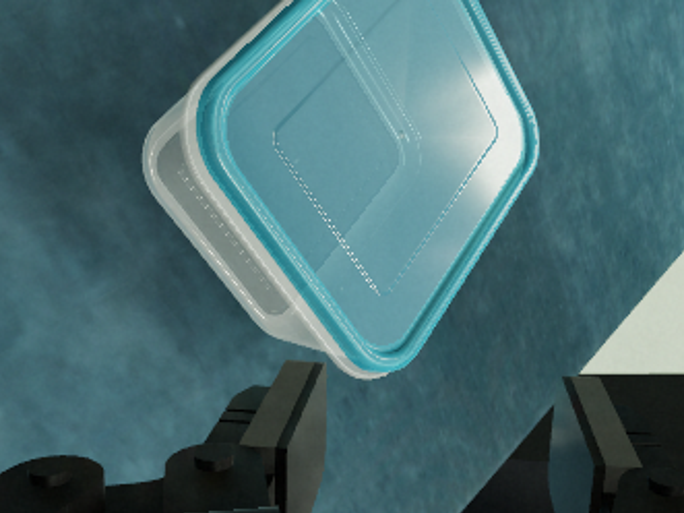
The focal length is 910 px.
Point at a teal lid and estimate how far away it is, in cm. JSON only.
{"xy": [406, 193], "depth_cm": 31.0}
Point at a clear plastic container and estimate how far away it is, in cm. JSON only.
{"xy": [271, 294], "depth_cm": 29.4}
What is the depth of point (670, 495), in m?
0.11
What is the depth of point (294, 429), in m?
0.13
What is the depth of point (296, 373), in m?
0.15
